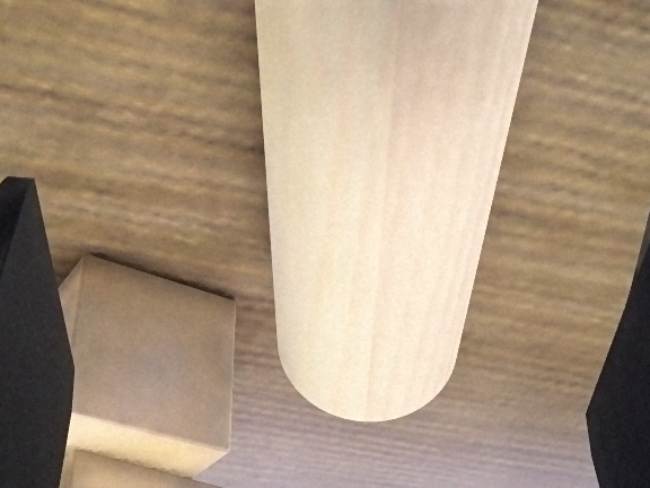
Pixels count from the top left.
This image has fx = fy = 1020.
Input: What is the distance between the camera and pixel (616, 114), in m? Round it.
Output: 0.15 meters
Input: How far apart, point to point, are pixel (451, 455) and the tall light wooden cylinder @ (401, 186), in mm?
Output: 147 millimeters
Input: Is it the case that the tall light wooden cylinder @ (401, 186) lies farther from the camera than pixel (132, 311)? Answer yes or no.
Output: No
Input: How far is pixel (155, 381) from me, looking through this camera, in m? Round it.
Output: 0.17 meters
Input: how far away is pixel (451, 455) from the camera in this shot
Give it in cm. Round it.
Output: 24 centimeters
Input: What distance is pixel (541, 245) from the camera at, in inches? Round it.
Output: 7 inches
